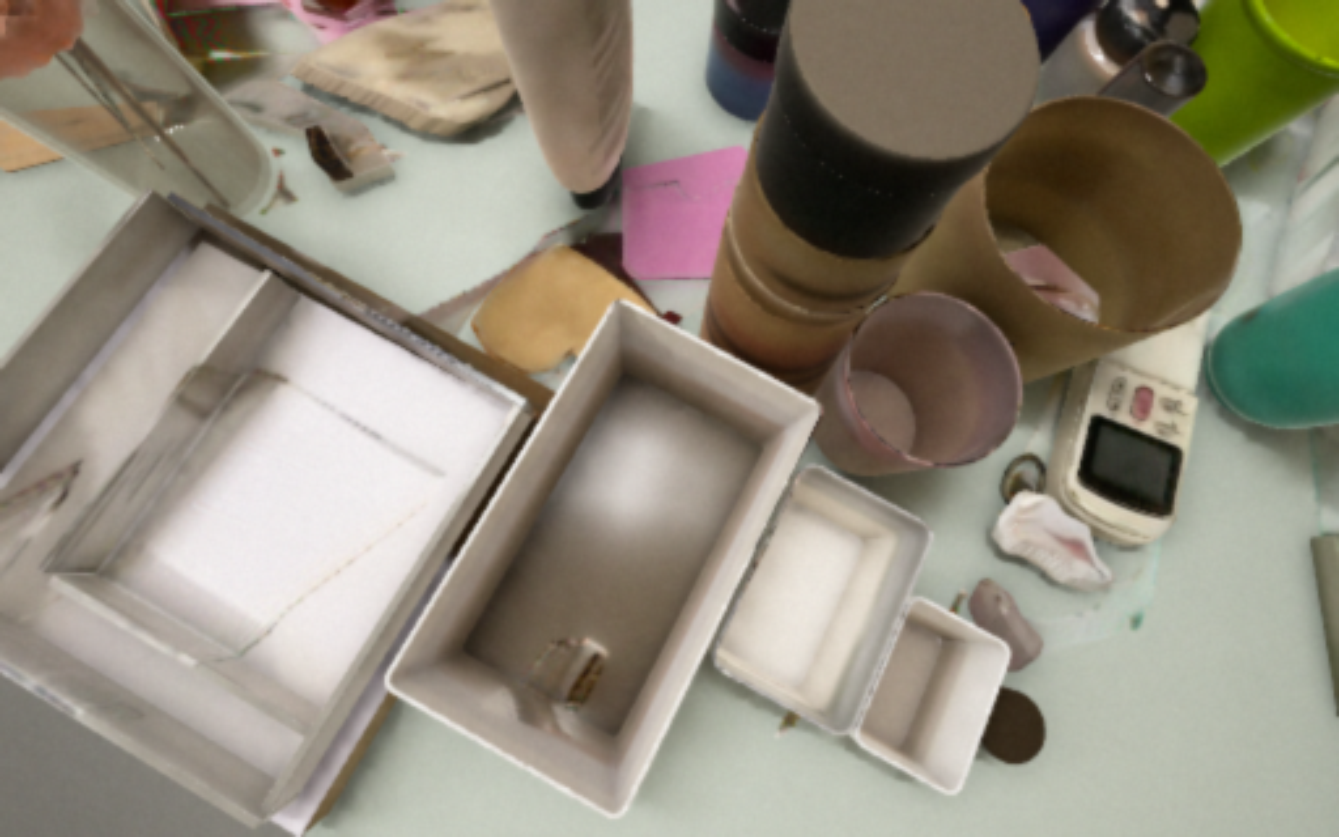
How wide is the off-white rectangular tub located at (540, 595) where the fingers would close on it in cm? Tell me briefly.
10.0 centimetres wide.

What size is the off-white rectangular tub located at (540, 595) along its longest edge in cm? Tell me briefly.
I'd say 17.7 centimetres.

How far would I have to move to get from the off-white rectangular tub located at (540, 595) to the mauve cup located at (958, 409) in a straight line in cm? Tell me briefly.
~22.0 centimetres

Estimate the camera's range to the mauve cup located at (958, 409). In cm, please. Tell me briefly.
It's about 30.6 centimetres away.

